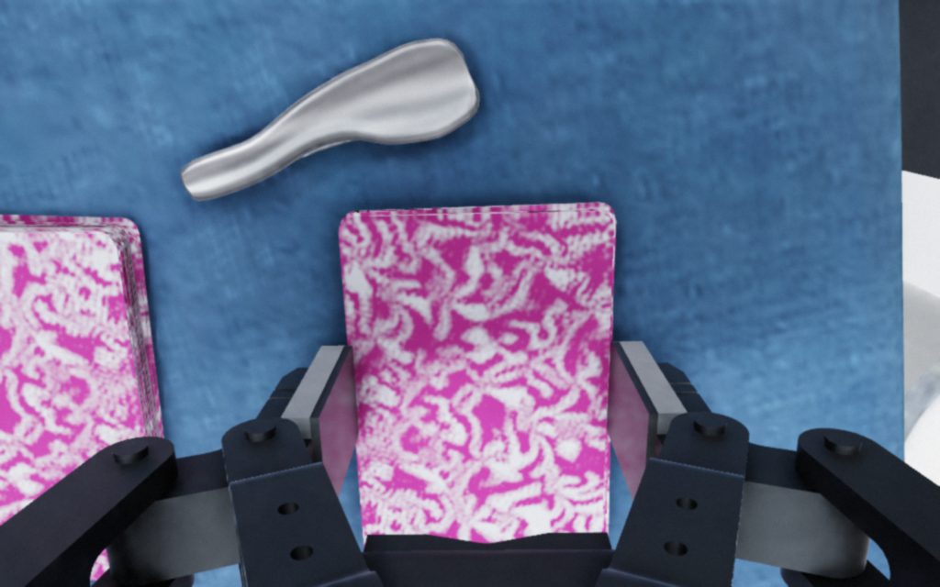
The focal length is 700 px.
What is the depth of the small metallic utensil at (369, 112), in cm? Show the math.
Physical size ≈ 6.2 cm
Opposite edges: (187, 190), (468, 71)
Apparent size = √((468 - 187)² + (190 - 71)²) = 305 px
Distance = focal length · physical size / apparent size = 700 · 6.2 / 305 = 14.2 cm
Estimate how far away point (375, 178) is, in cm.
14.9
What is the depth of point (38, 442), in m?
0.160
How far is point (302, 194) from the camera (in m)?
0.150
